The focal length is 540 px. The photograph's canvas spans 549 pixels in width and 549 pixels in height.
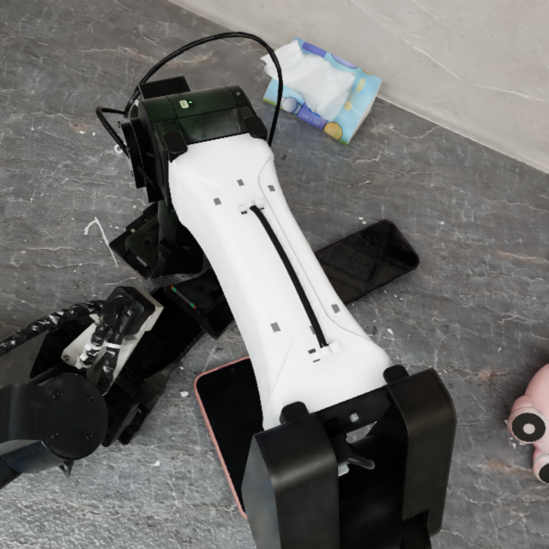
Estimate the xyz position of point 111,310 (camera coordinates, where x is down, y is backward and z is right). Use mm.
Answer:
(25, -377, -114)

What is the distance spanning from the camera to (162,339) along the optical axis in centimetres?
57.0

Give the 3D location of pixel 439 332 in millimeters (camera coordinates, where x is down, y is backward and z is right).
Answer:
(69, -640, 196)

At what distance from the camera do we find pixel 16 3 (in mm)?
756

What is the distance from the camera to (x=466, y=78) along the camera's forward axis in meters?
0.745

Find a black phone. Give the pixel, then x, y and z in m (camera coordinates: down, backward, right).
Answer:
[356, 256], at (-0.022, -0.654, 0.099)

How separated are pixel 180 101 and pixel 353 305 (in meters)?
0.362

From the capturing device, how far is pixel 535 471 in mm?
564

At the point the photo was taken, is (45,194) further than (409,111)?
No

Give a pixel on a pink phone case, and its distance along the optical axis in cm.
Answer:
[230, 481], 52.1 cm

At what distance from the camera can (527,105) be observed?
0.742 meters

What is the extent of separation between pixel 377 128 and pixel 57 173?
1.416ft

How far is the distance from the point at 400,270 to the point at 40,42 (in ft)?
1.865

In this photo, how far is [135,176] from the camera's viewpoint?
1.183 feet

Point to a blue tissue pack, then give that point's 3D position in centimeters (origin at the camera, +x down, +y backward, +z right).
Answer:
(346, 101), at (-22.6, -70.5, 9.4)

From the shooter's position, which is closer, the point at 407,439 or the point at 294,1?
the point at 407,439

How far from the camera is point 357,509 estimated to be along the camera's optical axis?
27.3 centimetres

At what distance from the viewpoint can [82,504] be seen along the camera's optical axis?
19.70 inches

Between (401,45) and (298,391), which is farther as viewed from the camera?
(401,45)

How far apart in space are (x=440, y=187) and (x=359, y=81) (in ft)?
0.588
